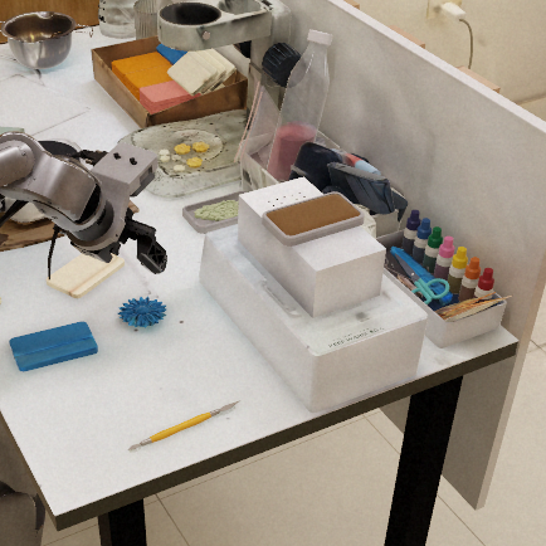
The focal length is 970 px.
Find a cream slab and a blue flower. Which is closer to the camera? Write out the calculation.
Cream slab: at (190, 76), depth ≈ 152.4 cm
Blue flower: at (144, 315), depth ≈ 112.6 cm
Compare the depths: 112.6 < 152.4
Closer: blue flower
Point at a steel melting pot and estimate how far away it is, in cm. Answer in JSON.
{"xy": [35, 33], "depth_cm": 168.9}
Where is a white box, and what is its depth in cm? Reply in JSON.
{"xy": [323, 263], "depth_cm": 97.6}
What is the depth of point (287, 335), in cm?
100.6
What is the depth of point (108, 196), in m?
0.981
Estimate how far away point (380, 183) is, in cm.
114.9
